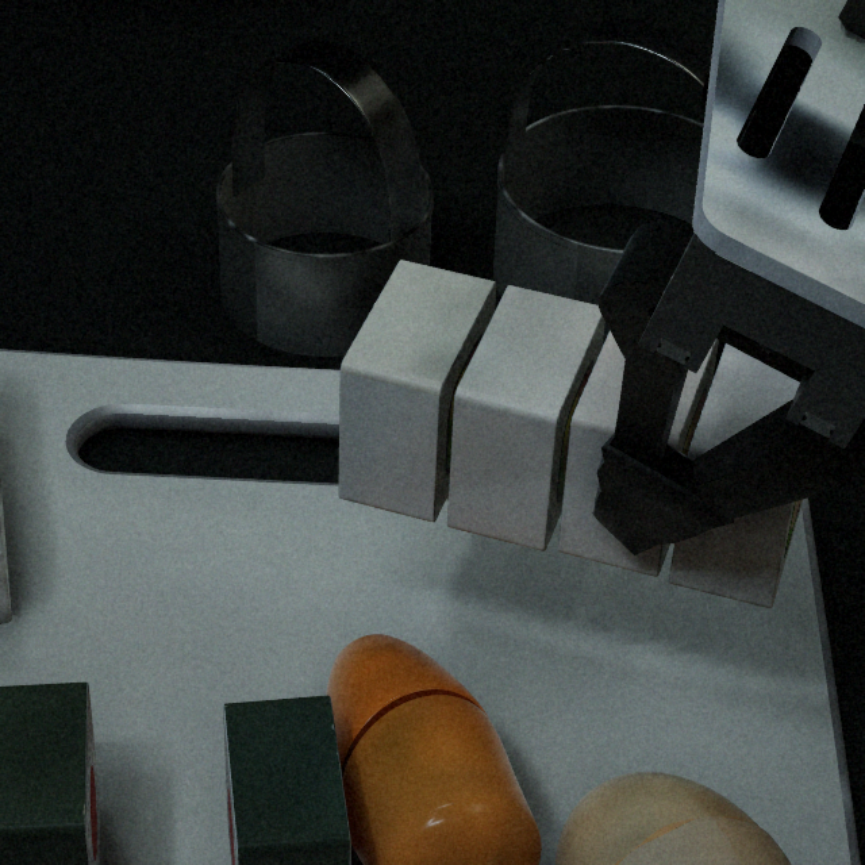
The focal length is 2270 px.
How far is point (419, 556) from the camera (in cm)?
52.0
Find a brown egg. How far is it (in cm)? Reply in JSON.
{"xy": [592, 827], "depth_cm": 41.9}
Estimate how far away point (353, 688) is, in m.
0.451
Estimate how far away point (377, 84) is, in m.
0.559
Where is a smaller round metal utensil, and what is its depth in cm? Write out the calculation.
Position in the image: (325, 192)
Opposite edges: (325, 40), (325, 356)
Size in the image = 356 - 40 = 316 px
Real size: about 8.1 cm
Distance from the camera = focal length * real size / size in the image = 2270 * 8.1 / 316 = 58.2 cm
